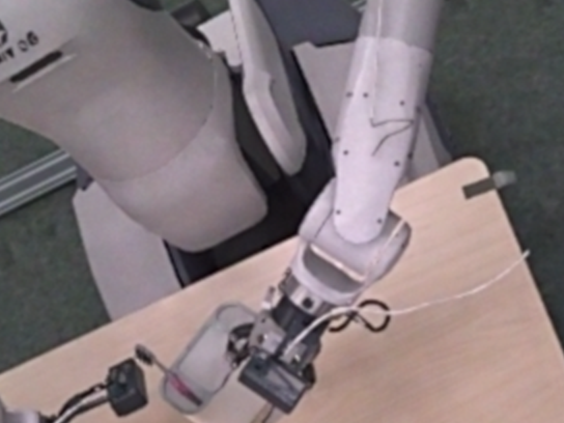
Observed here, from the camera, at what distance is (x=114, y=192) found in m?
1.946

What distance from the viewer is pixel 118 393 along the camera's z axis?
1.612 m

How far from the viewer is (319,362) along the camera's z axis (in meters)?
1.866

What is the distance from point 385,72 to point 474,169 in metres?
0.430

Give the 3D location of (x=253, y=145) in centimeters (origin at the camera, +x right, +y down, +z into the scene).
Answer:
(-3.8, -8.9, 202.3)

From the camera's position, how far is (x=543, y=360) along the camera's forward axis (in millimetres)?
1742

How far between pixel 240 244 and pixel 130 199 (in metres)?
0.487

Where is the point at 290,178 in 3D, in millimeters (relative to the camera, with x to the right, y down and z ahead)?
(14, -53, 2404)

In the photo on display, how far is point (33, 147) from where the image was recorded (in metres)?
3.091

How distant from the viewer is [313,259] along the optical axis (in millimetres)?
1581

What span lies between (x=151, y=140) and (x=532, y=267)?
0.874 metres

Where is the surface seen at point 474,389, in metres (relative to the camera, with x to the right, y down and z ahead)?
(0.230, 0.213, 1.760)

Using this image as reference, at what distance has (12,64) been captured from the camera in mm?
1653

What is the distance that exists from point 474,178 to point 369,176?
43.5 centimetres

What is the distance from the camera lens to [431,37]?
60.61 inches

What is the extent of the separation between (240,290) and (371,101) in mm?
529

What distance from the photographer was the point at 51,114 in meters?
1.792
